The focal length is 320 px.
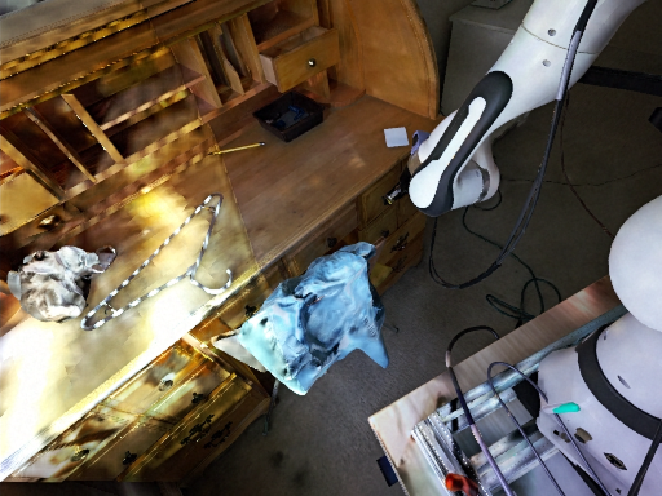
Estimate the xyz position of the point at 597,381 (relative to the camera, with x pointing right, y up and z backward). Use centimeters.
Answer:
(30.2, -15.1, -36.0)

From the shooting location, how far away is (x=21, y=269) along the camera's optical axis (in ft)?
2.02

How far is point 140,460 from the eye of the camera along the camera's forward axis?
0.82 meters

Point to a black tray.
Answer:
(298,129)

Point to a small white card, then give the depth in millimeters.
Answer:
(397, 140), 898 millimeters

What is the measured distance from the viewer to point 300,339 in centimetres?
54.5

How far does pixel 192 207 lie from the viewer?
846 mm

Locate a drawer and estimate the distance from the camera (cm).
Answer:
(206, 379), 82.3 cm

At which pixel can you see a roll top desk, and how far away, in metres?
(62, 66), 0.551 metres

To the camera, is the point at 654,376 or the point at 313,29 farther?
the point at 313,29

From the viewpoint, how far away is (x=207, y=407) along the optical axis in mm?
891

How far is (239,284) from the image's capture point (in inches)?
27.02

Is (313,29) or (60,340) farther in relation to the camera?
(313,29)

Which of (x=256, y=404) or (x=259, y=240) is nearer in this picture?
(x=259, y=240)

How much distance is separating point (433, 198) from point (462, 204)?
7.4 cm

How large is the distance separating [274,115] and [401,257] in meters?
0.72

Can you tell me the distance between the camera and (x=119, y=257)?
0.77 m

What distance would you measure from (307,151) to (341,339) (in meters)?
0.55

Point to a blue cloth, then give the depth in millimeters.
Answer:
(343, 323), 623 millimeters

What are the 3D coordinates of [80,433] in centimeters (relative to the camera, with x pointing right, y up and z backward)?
(-48.7, -36.1, -61.9)

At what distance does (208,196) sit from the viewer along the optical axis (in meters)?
0.85

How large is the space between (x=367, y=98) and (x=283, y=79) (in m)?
0.34
